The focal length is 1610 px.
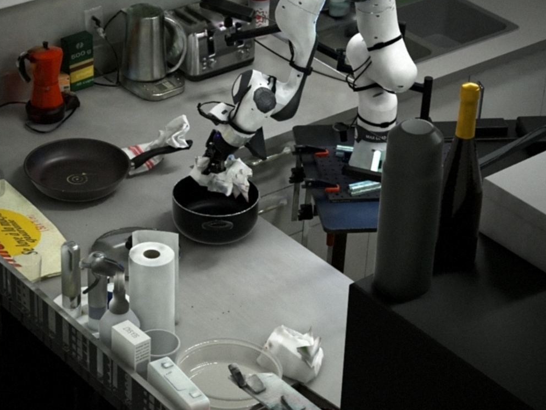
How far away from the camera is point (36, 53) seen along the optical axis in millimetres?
4930

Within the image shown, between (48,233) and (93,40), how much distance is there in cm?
98.4

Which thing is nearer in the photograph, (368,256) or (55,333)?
(55,333)

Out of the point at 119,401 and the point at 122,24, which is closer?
the point at 119,401

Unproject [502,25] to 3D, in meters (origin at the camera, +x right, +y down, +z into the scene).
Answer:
(0.832, -0.650, 5.834)

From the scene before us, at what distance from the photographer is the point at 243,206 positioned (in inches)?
182.07

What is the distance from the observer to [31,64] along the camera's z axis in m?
4.942

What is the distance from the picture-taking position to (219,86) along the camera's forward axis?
5.296m

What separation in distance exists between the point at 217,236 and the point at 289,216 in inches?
34.87

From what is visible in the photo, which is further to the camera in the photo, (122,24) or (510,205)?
(122,24)

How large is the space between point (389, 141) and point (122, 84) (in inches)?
100.33

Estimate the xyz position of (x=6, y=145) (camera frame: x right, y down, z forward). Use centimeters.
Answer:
(-81.1, -18.1, 489.4)

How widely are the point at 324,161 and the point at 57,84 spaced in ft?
2.923

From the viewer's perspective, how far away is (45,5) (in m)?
5.060

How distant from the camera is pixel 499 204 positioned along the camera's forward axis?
10.086ft

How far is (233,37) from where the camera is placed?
5.044 meters

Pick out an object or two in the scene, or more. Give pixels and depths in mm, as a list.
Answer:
- steel electric kettle (138,26): 5130 mm
- flask (408,240): 2876 mm
- spray bottle (117,312): 3892 mm
- dark frying pan (97,159): 4822 mm
- green coffee packet (77,64): 5161 mm

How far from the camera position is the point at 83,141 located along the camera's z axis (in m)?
4.831
